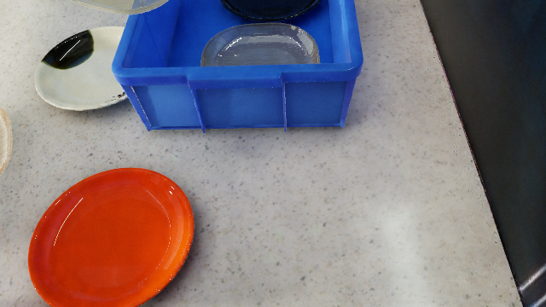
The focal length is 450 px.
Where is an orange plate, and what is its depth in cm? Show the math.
Location: (74, 250)
Endpoints: (31, 237), (192, 237)
Apparent size = 192 - 31 = 161 px
Real size ≈ 15.1 cm
Depth = focal length · real size / apparent size = 450 · 15.1 / 161 = 42.2 cm
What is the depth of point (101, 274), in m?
0.411
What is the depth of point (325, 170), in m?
0.473
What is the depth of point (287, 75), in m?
0.426
